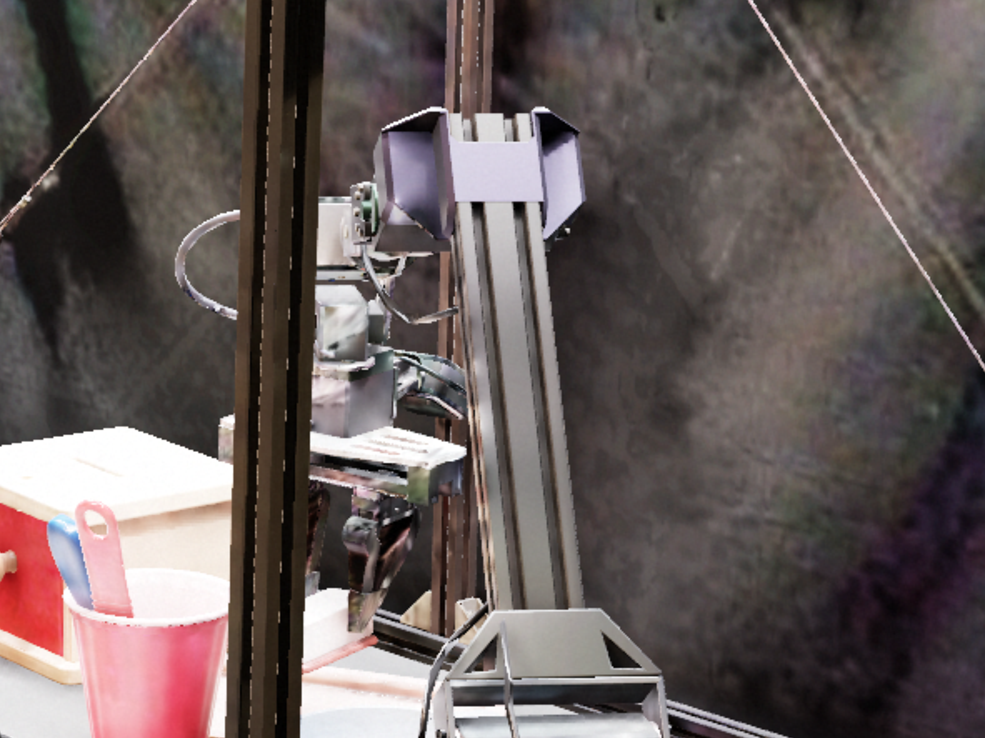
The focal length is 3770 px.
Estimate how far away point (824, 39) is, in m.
2.060
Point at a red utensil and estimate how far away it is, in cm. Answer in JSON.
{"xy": [107, 598], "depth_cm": 204.8}
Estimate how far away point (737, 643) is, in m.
2.183
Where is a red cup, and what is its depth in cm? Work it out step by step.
Position in the image: (152, 663)
Edge pixels: (83, 691), (217, 691)
Apparent size = 217 - 83 = 134 px
True size ≈ 7.4 cm
Depth = focal length × true size / apparent size = 3770 × 7.4 / 134 = 208.2 cm
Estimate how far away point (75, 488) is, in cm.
230.1
